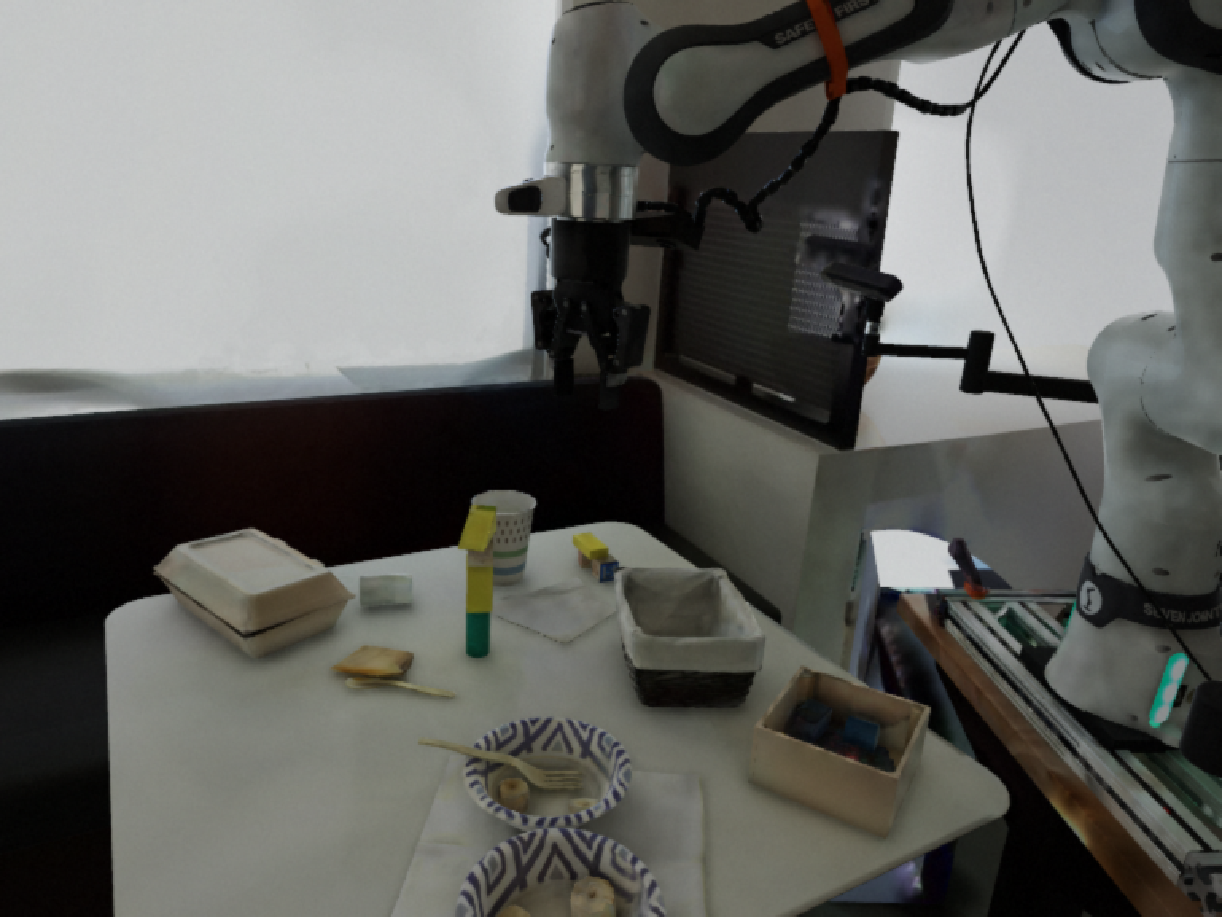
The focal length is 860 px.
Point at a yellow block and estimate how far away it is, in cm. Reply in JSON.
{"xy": [473, 538], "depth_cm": 94.0}
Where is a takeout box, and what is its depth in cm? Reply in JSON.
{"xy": [269, 612], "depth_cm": 95.8}
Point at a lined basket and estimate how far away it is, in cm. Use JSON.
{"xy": [712, 629], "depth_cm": 105.2}
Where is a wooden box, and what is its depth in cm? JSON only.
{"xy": [858, 807], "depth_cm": 76.5}
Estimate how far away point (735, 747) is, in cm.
87.2
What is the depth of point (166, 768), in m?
0.79
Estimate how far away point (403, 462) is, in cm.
175.9
